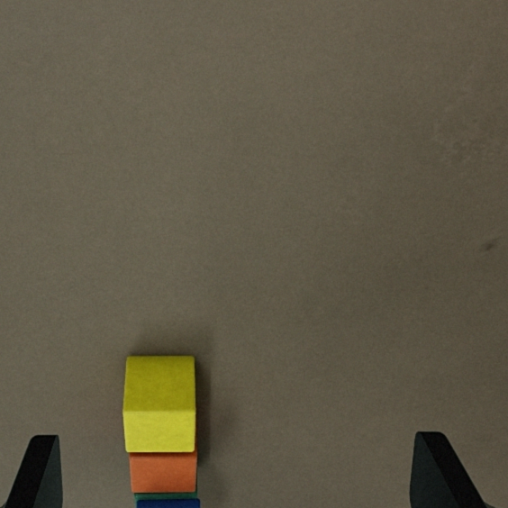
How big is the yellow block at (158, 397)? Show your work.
Physical size ≈ 6.8 cm
Edge pixels: (158, 356), (158, 451)
Apparent size = 451 - 356 = 95 px
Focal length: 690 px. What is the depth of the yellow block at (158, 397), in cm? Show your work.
Distance = focal length · physical size / apparent size = 690 · 6.8 / 95 = 49.4 cm
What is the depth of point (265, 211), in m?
0.426
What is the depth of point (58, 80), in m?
0.367
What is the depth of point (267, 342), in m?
0.503
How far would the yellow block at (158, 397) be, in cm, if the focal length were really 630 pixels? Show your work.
Distance = focal length · physical size / apparent size = 630 · 6.8 / 95 = 45.1 cm
